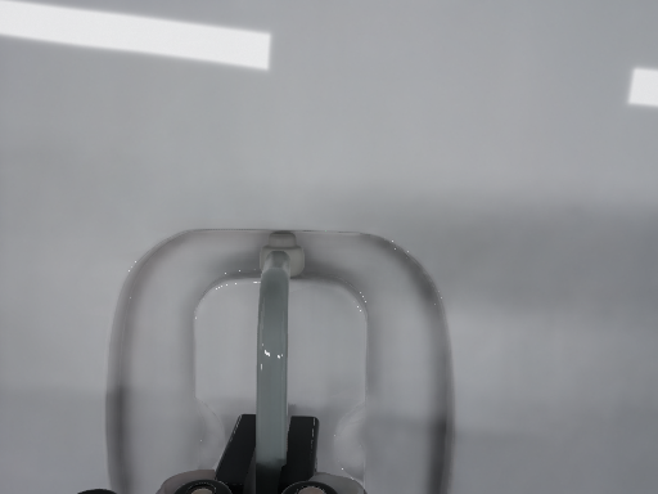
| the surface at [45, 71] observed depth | 6.1 in |
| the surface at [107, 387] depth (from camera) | 6.7 in |
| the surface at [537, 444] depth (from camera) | 6.6 in |
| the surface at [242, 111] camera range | 6.1 in |
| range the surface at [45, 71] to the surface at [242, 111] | 2.1 in |
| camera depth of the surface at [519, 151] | 6.1 in |
